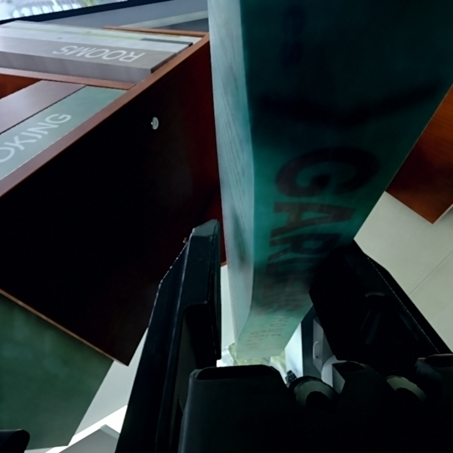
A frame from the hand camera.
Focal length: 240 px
**Is the brownish mauve book located at [24, 108] located at the right of the gripper, in this picture?
A: No B: Yes**
A

**How deep is the brownish mauve book located at [24, 108] relative to the fingertips, in the gripper's pointing direction?
A: 4.8 inches B: 2.2 inches C: 1.0 inches D: 0.5 inches**
B

